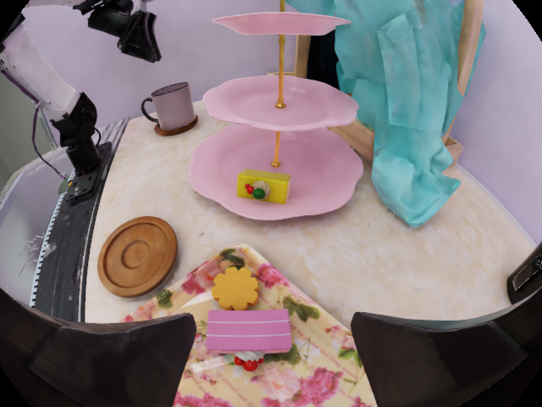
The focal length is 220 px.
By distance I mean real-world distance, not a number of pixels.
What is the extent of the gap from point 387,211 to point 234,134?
0.290m

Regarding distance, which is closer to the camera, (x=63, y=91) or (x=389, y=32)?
(x=389, y=32)

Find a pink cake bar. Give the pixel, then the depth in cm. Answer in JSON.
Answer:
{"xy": [225, 331], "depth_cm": 14.2}

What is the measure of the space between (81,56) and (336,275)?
2.703ft

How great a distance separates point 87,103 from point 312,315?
19.19 inches

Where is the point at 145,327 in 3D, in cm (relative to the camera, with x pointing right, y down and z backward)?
(-4.3, 4.2, -5.7)

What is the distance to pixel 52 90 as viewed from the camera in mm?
187

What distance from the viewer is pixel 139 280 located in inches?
7.53

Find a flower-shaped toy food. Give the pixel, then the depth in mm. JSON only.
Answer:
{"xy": [244, 293], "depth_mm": 184}

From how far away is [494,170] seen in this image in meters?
0.296

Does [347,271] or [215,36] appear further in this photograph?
[215,36]

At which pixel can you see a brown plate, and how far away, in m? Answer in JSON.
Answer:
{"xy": [143, 240], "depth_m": 0.228}

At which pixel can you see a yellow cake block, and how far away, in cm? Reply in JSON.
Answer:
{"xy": [249, 187], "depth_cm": 25.2}

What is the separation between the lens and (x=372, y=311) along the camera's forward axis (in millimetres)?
179

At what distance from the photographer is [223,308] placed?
0.585 feet

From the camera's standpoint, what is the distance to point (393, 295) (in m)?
0.189

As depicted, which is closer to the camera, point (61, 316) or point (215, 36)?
point (61, 316)

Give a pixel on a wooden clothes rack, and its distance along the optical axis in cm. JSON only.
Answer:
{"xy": [463, 57], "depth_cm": 17.8}

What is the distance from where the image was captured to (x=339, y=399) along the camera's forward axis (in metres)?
0.120

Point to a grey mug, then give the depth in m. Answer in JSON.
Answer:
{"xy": [178, 104], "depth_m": 0.394}

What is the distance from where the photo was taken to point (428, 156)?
25.0 centimetres

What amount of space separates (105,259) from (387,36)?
1.290ft

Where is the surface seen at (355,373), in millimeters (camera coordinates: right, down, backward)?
(72, 145, -136)
